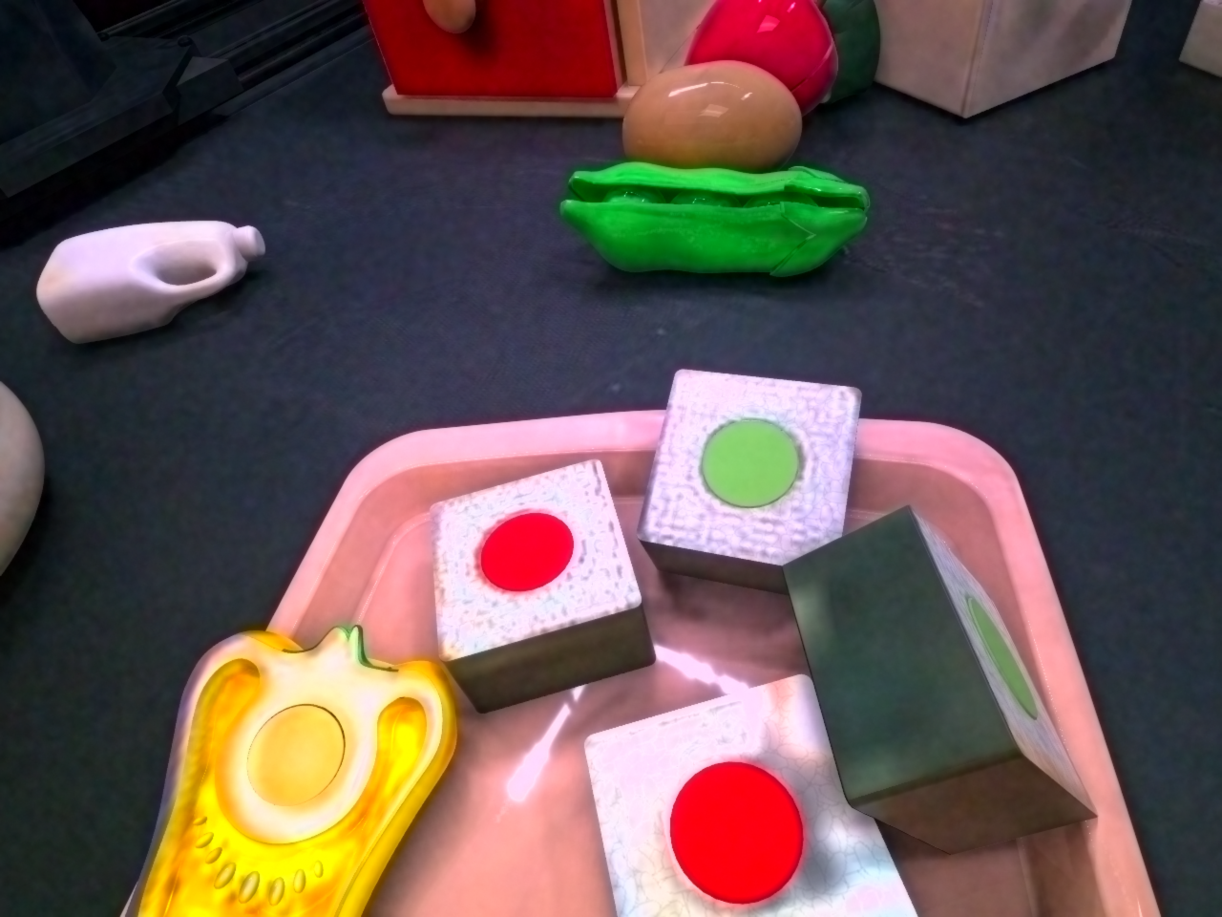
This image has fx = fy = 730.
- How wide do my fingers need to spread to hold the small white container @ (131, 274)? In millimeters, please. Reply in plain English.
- roughly 38 mm
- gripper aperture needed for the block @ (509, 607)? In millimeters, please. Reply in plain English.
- 37 mm, roughly.
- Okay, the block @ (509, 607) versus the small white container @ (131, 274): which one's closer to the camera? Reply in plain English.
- The block is nearer.
